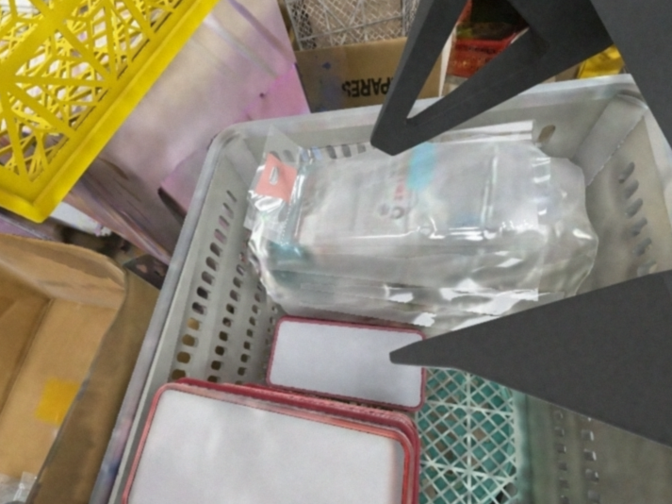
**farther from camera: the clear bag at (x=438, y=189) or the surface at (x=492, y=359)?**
The clear bag at (x=438, y=189) is the more distant one.

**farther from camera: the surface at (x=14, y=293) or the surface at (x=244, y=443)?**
The surface at (x=14, y=293) is the more distant one.

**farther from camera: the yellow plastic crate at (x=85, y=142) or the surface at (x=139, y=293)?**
The surface at (x=139, y=293) is the more distant one.

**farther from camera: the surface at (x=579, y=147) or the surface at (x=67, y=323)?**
The surface at (x=67, y=323) is the more distant one.

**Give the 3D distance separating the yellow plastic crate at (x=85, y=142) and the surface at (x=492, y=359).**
Somewhere around 9.9 inches.

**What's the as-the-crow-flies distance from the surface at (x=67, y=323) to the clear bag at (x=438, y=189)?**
Approximately 19.0 inches.

